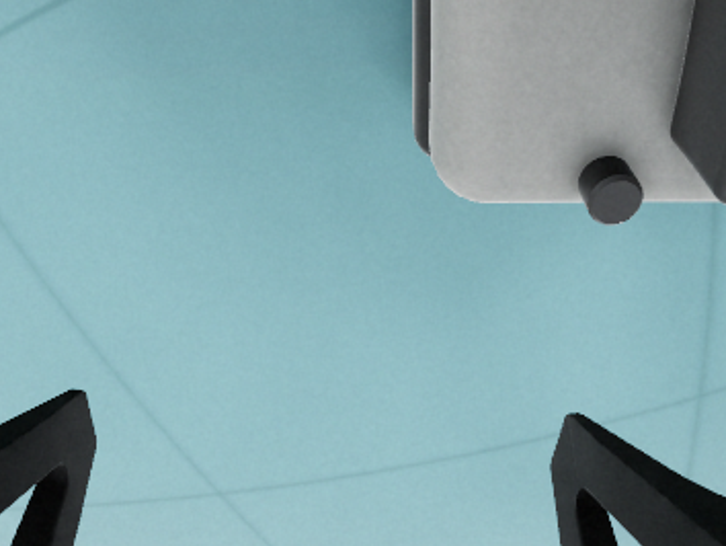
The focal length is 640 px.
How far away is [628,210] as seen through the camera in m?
0.400

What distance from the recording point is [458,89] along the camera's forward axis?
1.282ft

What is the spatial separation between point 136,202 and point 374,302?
11.67 inches

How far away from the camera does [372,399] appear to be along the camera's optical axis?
0.874m

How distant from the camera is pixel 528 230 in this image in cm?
69.1

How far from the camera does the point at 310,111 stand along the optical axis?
0.600m

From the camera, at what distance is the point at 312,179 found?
0.650 metres

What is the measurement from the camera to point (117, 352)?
0.820 meters

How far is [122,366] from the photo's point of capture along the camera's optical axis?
2.752ft

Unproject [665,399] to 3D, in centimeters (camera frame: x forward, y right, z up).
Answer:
(89.0, 45.7, -19.3)

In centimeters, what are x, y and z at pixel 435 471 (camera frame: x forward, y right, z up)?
(99.4, 11.7, -31.7)

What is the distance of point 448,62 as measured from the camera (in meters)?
0.386

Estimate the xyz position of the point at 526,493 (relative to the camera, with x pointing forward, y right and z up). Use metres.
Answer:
(1.049, 0.283, -0.382)

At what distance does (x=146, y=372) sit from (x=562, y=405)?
59.0cm

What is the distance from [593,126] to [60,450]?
1.245 ft

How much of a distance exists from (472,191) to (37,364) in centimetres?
70.6

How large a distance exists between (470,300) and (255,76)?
1.187 feet

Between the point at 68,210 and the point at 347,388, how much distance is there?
0.428 m
